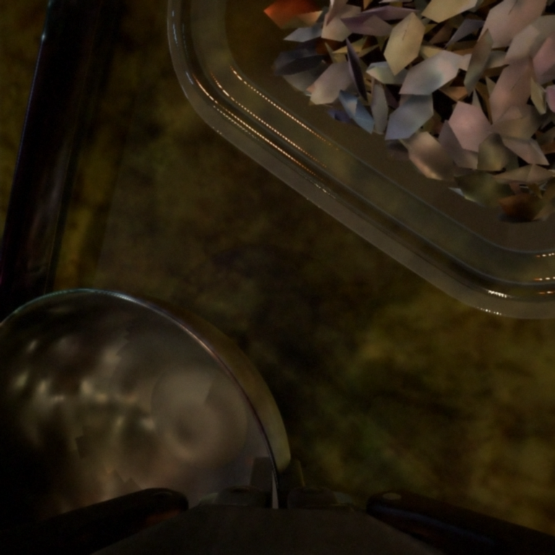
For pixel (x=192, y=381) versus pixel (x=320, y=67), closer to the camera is pixel (x=320, y=67).
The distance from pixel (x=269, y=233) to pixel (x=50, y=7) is 0.113 meters.
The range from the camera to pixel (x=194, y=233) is 0.249 meters.
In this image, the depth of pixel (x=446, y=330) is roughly 0.222 meters.
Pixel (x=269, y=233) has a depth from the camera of 0.239 meters.
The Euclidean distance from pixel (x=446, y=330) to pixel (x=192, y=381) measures 0.100 meters.
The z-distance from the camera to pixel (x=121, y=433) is 0.252 meters.
